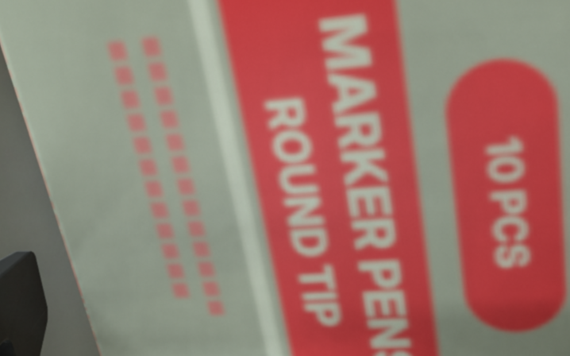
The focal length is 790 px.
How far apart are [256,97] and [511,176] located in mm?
36

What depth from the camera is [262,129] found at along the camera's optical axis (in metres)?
0.11

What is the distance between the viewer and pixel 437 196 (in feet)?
0.35

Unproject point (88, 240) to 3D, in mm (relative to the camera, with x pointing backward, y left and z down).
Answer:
(-123, 30, 10)

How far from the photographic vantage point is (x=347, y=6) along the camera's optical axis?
9.9cm

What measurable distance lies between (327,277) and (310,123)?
0.96 inches

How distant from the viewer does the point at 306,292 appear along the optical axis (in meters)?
0.12

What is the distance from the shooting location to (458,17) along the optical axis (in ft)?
0.32

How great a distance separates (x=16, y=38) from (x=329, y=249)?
5.3 centimetres

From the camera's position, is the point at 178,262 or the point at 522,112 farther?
the point at 178,262

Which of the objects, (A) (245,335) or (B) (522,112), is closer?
(B) (522,112)

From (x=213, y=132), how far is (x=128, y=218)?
0.02m

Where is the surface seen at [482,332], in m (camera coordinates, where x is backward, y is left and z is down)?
(-0.116, -0.029, 0.023)

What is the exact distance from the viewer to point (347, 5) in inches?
3.91

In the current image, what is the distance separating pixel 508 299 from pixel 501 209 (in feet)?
0.05

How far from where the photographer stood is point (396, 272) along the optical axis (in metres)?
0.11

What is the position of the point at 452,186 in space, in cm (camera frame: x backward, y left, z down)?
(-10.7, -2.3, 0.1)

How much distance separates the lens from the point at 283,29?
10.2 centimetres

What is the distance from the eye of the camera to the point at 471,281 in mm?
113

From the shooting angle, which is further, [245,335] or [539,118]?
[245,335]
